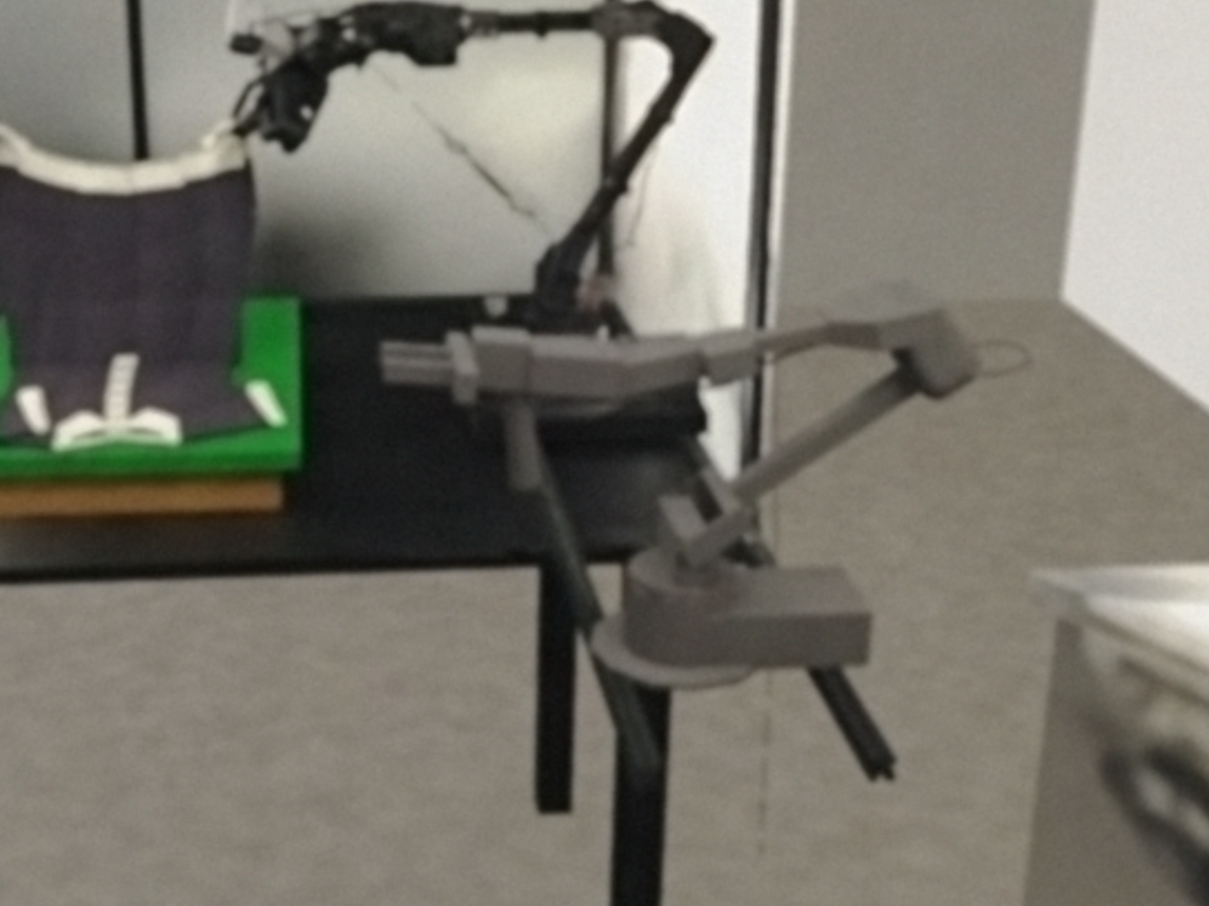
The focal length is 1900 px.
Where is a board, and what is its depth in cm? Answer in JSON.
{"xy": [163, 466], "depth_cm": 188.5}
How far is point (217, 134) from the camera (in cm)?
213.1
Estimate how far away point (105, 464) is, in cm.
188.1
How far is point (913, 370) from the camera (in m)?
1.501
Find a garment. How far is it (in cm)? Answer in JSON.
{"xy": [125, 252], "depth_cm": 215.6}
